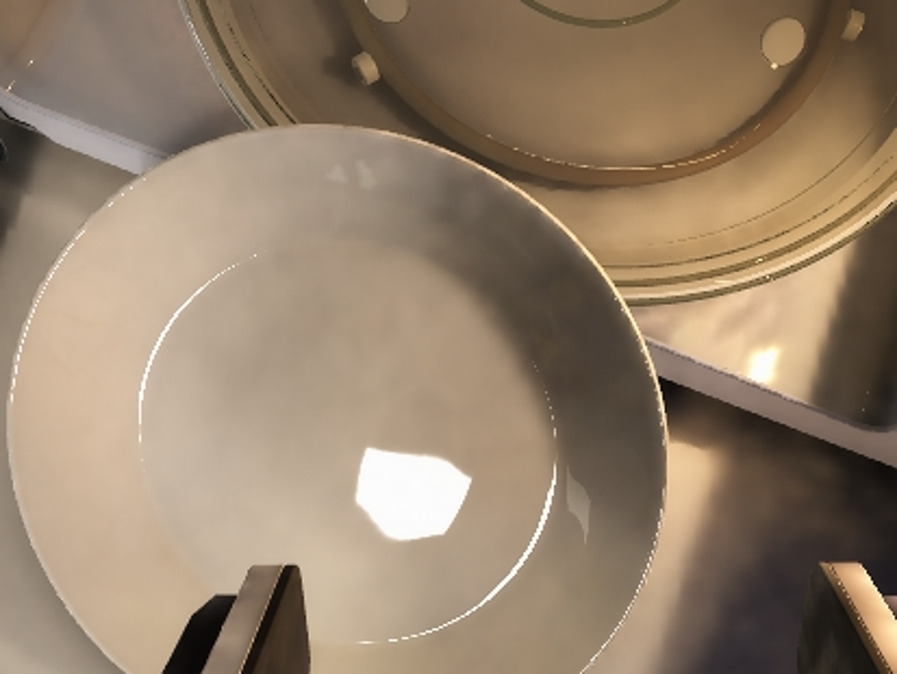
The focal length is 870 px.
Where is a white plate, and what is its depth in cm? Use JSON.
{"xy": [461, 472], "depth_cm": 26.2}
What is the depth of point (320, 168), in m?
0.233
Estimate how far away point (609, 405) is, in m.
0.247
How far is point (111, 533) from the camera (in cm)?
26.8
